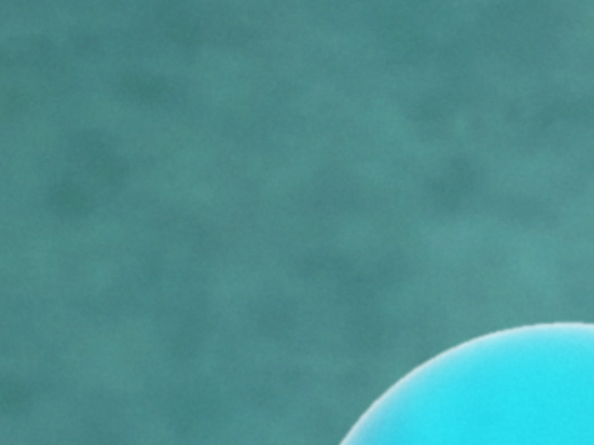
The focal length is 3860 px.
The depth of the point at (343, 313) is 535mm.
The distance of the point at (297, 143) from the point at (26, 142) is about 39mm.
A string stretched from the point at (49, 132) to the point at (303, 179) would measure 38mm.
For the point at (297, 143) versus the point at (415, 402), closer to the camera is the point at (415, 402).
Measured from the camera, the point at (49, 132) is 559mm away.
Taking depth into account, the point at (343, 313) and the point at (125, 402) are 34mm apart.
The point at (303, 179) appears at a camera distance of 553mm.
